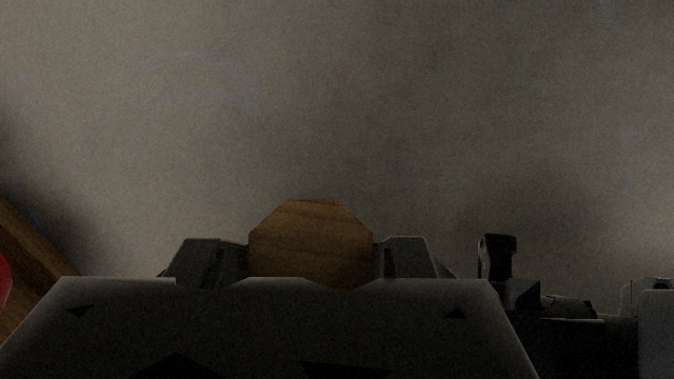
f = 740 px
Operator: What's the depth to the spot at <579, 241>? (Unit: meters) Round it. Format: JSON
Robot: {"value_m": 0.31}
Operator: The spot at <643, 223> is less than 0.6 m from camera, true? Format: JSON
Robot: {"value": true}
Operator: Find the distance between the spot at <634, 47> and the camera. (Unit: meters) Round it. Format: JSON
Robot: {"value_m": 0.25}
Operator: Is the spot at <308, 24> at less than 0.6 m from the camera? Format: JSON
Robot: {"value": true}
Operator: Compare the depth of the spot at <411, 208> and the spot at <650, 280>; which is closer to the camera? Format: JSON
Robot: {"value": "spot at <650, 280>"}
